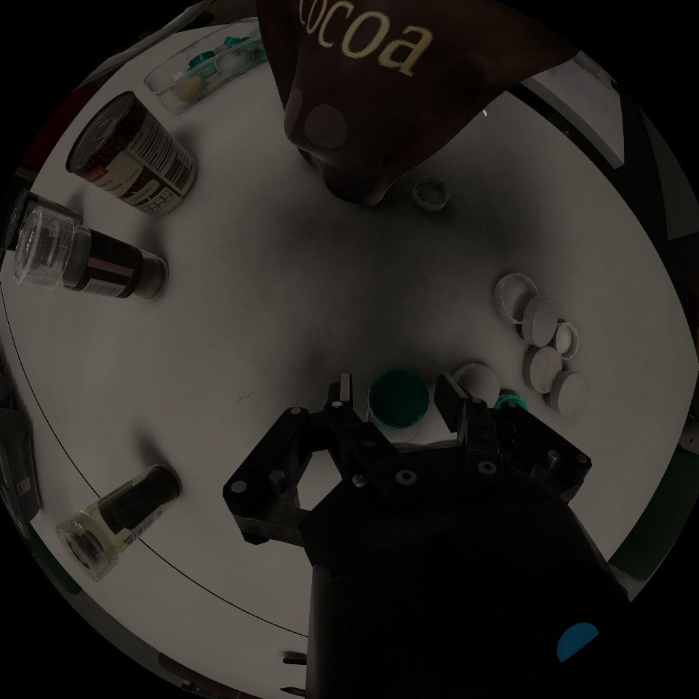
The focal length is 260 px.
Depth estimate for point (224, 616), please. I need it in inches. Answer in JSON.
=> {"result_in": 8}
In three-dimensional space, how far apart are the shaker @ (152, 493) and the white disc @ (574, 388), in inches? Answer in JSON.
=> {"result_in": 14}
Give me the depth of the white disc @ (574, 388). I need it in inches. Answer in JSON.
=> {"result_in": 6}
How much further from the camera does the shaker @ (152, 493) appear to be than the tin can @ (133, 158), in inches? Answer in JSON.
=> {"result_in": 2}
Depth of point (348, 456) from the viewer, in inches? Answer in JSON.
=> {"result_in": 4}
Camera distance of point (321, 166), in inches? Answer in JSON.
=> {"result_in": 6}
